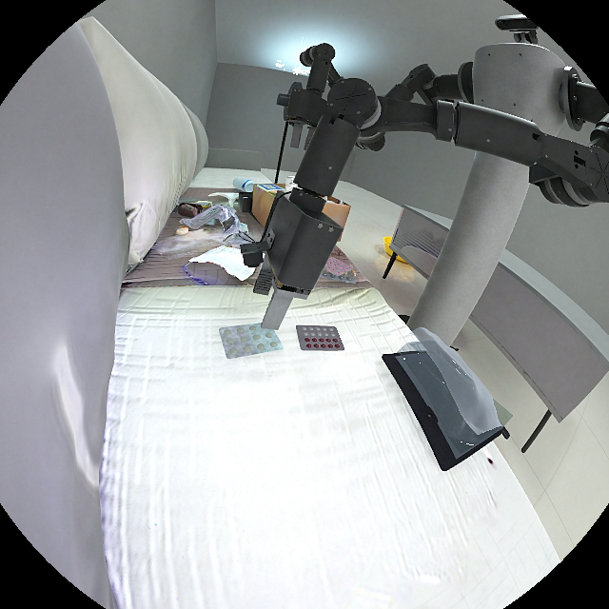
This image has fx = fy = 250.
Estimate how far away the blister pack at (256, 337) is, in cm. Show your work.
True span ≈ 7.5 cm
Edges: (222, 343), (276, 334)
Span in the image = sqrt((276 - 222)^2 + (343 - 334)^2) = 55 px
Distance = focal length * true span / span in the image = 250 * 7.5 / 55 = 34.1 cm
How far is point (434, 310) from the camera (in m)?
0.68
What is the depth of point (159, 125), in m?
0.31
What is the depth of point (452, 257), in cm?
60.5
